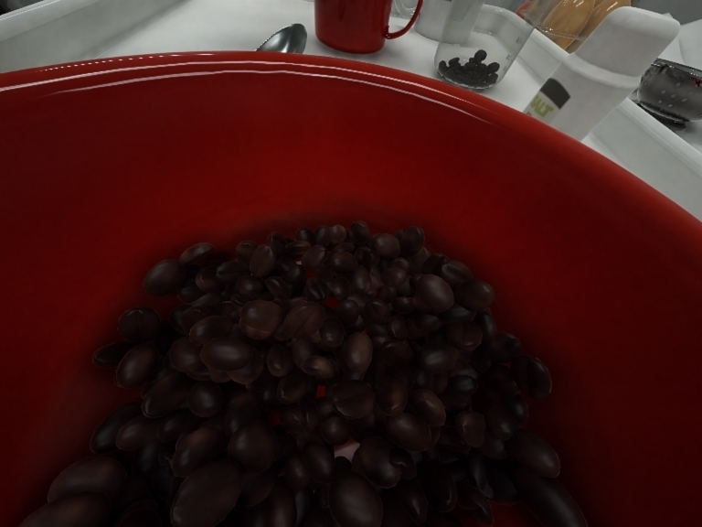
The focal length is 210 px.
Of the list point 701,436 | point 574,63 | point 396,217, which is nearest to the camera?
point 701,436

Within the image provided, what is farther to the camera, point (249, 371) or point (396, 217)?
point (396, 217)

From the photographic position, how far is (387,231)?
0.087 meters

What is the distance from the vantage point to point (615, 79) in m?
0.098

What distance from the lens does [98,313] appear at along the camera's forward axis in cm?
5.7

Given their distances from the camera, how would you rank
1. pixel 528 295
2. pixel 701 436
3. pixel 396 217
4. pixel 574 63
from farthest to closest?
pixel 574 63 → pixel 396 217 → pixel 528 295 → pixel 701 436

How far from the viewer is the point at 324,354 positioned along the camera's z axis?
70 mm

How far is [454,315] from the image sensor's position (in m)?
0.059

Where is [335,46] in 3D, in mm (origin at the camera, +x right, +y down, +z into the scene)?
(-16, -225, 213)

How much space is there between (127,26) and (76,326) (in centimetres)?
28.6

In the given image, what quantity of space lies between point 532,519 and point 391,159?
0.332ft

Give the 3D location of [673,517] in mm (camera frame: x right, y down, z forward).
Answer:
(54, 43, 35)

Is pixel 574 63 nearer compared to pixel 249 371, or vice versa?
pixel 249 371

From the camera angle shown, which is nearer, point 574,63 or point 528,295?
point 528,295

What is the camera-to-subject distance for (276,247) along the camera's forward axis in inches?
2.95

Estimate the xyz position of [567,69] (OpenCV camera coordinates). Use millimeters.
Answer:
(113, -101, 107)

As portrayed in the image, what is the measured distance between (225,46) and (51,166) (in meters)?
0.243

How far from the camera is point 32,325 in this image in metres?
0.047

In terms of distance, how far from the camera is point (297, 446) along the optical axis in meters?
0.057

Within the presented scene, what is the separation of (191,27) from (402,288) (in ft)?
1.086

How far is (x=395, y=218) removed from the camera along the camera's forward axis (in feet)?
0.275

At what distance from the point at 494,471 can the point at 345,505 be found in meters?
0.037
